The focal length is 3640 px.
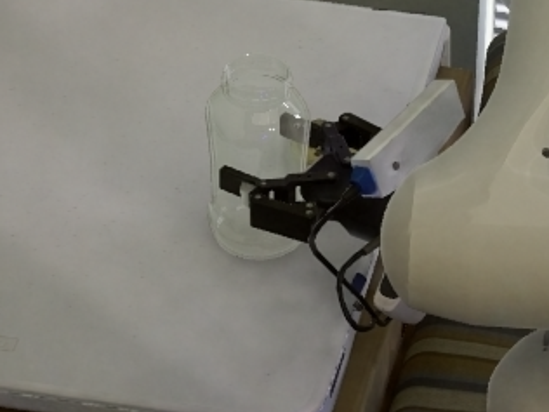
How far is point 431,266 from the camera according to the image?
2.347 meters

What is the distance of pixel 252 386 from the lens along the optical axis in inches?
117.18

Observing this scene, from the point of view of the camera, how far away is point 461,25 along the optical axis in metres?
3.884

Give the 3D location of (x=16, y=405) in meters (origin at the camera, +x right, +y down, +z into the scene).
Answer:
(-0.211, 0.163, 2.985)

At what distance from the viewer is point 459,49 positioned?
12.808 ft

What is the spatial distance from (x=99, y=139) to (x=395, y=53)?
299 mm

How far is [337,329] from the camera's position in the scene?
3.036m

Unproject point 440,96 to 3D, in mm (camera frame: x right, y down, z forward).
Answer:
(136, -89, 2976)

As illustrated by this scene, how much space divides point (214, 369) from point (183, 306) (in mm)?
86

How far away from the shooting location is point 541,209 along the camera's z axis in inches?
92.05

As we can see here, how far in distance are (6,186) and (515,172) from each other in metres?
0.927

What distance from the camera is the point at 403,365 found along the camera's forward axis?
10.190 feet

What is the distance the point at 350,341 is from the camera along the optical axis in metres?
3.057

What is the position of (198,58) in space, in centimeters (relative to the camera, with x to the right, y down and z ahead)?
(-6.9, -13.6, 334.7)

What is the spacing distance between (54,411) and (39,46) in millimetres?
496

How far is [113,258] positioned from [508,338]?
1.126ft

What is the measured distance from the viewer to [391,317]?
2.990 meters
